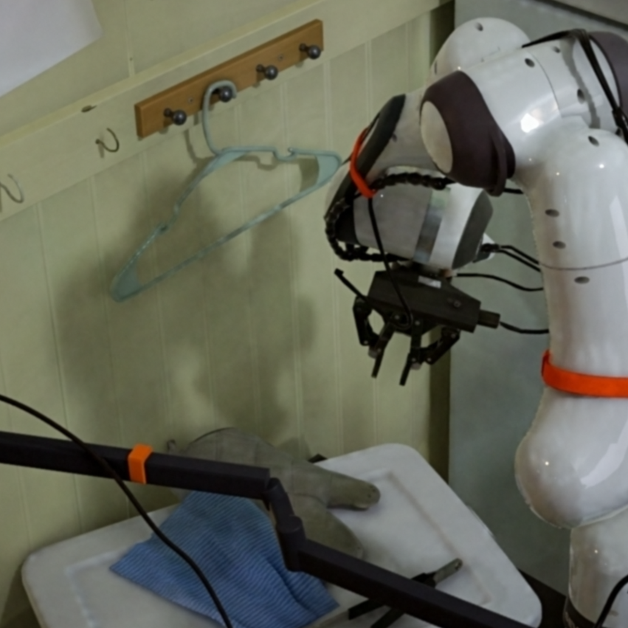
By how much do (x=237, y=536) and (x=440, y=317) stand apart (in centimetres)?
46.1

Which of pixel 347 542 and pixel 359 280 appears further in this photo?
pixel 359 280

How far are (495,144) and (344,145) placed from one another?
97.8 centimetres

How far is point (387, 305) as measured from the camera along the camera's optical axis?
221.6cm

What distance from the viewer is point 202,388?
8.680ft

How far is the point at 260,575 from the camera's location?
2434 mm

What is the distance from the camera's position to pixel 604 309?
171.0 cm

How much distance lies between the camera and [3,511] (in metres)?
2.438

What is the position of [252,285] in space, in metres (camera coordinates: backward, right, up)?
(-2.642, -0.086, 0.040)

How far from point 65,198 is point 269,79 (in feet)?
1.012

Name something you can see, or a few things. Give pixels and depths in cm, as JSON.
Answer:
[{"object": "light blue clothes hanger", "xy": [122, 288], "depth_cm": 238.2}]

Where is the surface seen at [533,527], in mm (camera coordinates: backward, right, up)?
(-3002, 346, -336)

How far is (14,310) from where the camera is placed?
2321 millimetres

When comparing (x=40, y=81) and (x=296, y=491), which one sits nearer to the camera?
(x=40, y=81)

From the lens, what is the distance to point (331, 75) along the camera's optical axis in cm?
260.3

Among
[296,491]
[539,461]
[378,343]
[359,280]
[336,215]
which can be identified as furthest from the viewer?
[359,280]

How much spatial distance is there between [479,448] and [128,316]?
0.763m

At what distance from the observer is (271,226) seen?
2628 mm
